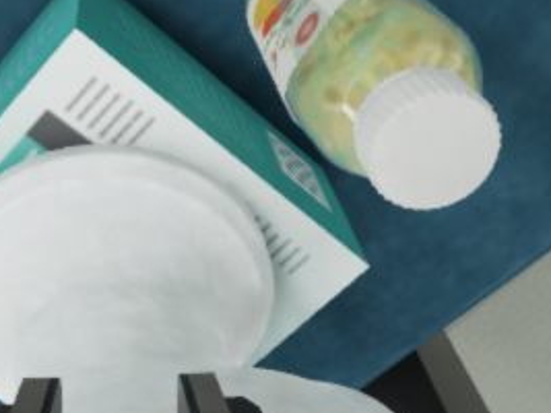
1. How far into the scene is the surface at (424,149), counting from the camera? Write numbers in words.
twenty-five centimetres
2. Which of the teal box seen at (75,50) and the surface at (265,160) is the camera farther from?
the surface at (265,160)
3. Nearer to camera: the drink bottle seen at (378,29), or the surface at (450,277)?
the drink bottle seen at (378,29)
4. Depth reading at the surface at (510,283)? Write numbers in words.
one hundred forty-eight centimetres
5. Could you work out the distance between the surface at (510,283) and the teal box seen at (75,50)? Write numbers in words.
one hundred twenty-nine centimetres
